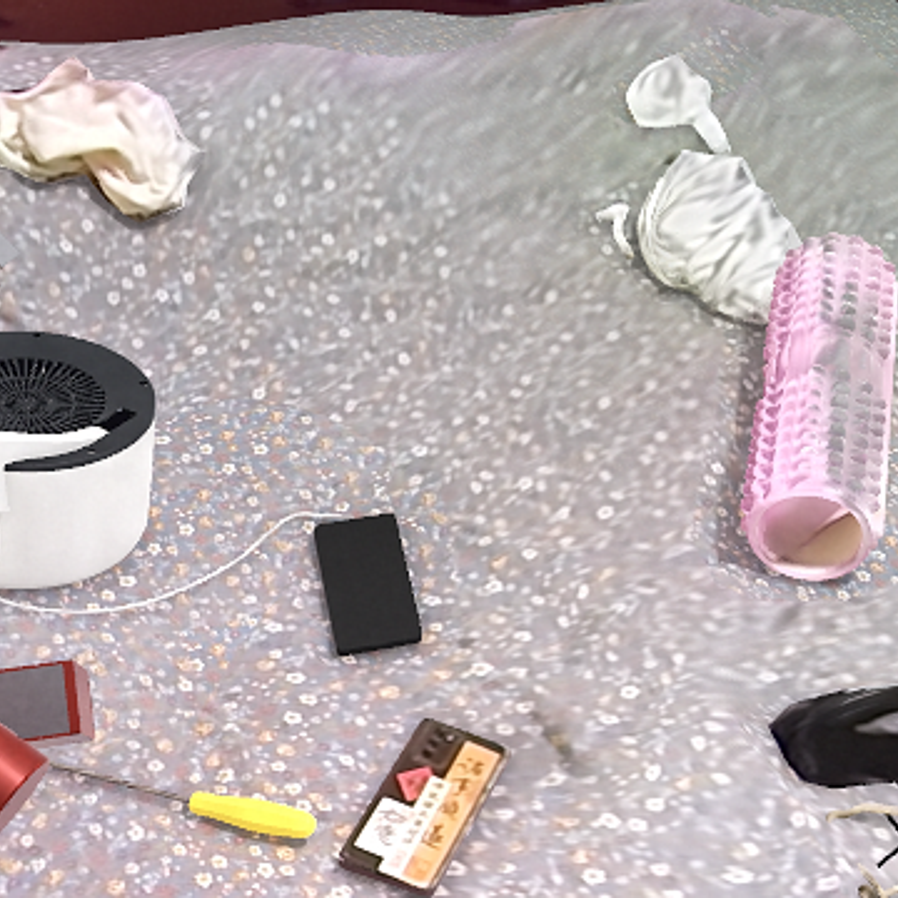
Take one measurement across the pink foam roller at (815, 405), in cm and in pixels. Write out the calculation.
True span ≈ 12.4 cm
Opposite edges: (756, 402), (890, 410)
Span in the image = √((890 - 756)² + (410 - 402)²) = 134 px
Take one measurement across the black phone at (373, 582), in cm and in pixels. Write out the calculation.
True span ≈ 7.3 cm
Opposite edges: (324, 592), (409, 575)
Span in the image = √((409 - 324)² + (592 - 575)²) = 87 px
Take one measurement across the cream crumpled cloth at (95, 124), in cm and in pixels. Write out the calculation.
True span ≈ 10.7 cm
Opposite edges: (74, 179), (113, 79)
Span in the image = √((113 - 74)² + (179 - 79)²) = 107 px
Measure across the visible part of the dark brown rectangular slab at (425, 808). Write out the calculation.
True span ≈ 7.6 cm
Opposite edges: (381, 783), (468, 832)
Span in the image = √((468 - 381)² + (832 - 783)²) = 100 px
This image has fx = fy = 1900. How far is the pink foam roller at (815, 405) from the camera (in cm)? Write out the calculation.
Depth = focal length · true span / span in the image = 1900 · 12.4 / 134 = 175.8 cm
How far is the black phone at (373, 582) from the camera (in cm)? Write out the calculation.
Depth = focal length · true span / span in the image = 1900 · 7.3 / 87 = 159.4 cm
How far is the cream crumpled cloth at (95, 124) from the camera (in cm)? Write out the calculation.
Depth = focal length · true span / span in the image = 1900 · 10.7 / 107 = 190.0 cm
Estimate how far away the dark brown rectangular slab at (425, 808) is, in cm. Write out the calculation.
Depth = focal length · true span / span in the image = 1900 · 7.6 / 100 = 144.4 cm
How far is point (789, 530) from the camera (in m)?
1.705
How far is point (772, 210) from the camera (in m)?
2.030
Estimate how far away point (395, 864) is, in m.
1.339
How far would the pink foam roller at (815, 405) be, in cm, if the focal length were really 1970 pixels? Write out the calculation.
Depth = focal length · true span / span in the image = 1970 · 12.4 / 134 = 182.3 cm
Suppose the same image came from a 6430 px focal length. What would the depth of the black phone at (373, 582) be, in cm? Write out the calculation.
Depth = focal length · true span / span in the image = 6430 · 7.3 / 87 = 539.5 cm
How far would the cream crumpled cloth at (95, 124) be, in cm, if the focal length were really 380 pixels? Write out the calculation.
Depth = focal length · true span / span in the image = 380 · 10.7 / 107 = 38.0 cm
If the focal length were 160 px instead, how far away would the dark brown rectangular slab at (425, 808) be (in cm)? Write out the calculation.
Depth = focal length · true span / span in the image = 160 · 7.6 / 100 = 12.2 cm
